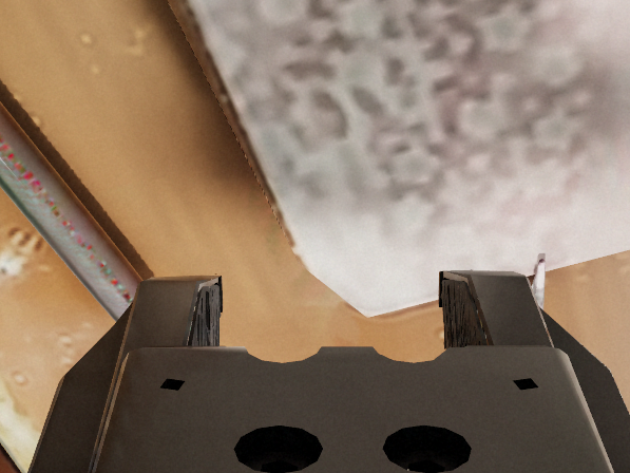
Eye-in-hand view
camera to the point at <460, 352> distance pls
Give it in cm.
About 9.5 centimeters.
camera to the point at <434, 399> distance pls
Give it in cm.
About 8.9 centimeters.
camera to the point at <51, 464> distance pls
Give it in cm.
About 12.2 centimeters.
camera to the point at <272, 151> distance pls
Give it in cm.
About 20.4 centimeters.
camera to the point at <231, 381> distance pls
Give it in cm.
About 9.1 centimeters.
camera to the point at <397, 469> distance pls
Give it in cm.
About 8.0 centimeters.
